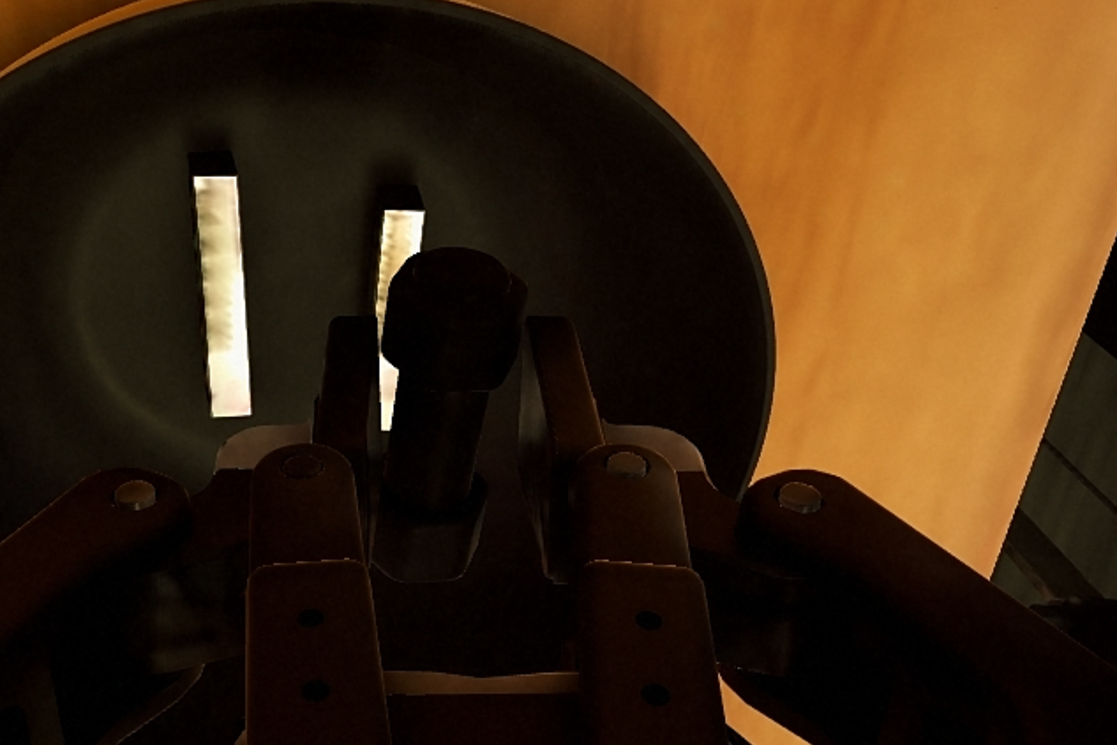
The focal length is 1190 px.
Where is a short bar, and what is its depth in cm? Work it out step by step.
Pixel: (219, 283)
Edges: (211, 151), (232, 416)
Apparent size = √((232 - 211)² + (416 - 151)²) = 266 px
Physical size ≈ 5.8 cm
Depth = focal length · physical size / apparent size = 1190 · 5.8 / 266 = 25.9 cm
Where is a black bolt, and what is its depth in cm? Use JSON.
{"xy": [470, 322], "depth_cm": 16.2}
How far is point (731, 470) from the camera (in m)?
0.232
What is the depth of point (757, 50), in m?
0.255
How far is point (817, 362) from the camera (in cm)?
30.4
